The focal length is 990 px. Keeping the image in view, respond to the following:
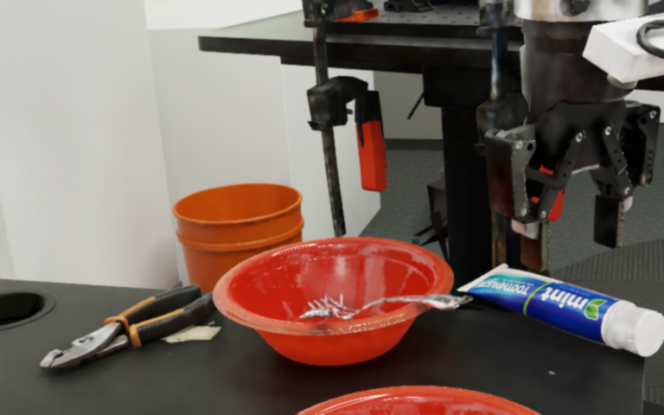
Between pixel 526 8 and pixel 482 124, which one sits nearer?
pixel 526 8

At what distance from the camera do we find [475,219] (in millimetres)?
996

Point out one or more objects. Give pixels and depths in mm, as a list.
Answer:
- fork [451,301]: 638 mm
- pliers [105,335]: 752 mm
- blue toothpaste tube [640,323]: 661 mm

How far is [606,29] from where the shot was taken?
576 millimetres

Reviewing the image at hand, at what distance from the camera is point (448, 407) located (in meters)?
0.552

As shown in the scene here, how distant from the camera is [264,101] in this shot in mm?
2531

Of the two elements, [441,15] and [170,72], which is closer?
[441,15]

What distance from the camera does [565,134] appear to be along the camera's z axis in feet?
2.198

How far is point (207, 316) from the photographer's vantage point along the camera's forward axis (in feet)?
2.597

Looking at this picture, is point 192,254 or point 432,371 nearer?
point 432,371

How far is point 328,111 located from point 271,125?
1.609m

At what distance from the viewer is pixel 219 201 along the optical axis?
8.149 feet

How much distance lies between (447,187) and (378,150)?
8.5cm

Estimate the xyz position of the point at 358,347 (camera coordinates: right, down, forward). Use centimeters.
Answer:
(1.8, 9.6, 68.0)

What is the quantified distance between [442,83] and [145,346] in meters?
0.393

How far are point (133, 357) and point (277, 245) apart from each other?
1525 mm

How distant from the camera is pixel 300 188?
2.645 metres

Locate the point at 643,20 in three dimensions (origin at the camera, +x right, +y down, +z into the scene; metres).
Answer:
(0.188, -0.113, 0.596)
